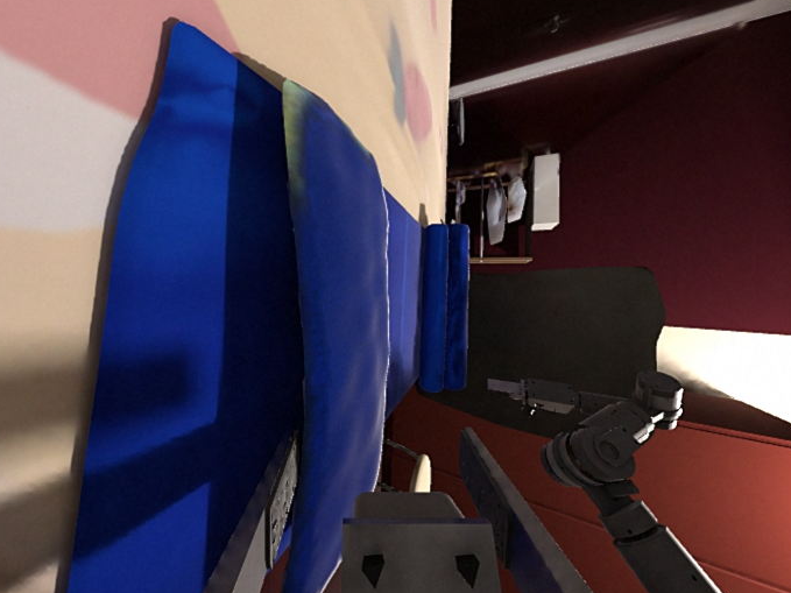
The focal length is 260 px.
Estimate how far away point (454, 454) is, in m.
1.679
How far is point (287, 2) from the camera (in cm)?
16.8
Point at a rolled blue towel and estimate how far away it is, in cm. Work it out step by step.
Location: (433, 375)
Edges: (430, 391), (437, 223)
Size in pixels = √((437 - 430)² + (391 - 223)²) = 168 px
Real size ≈ 31.2 cm
Depth = focal length · real size / size in pixels = 260 · 31.2 / 168 = 48.3 cm
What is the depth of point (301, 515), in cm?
12.8
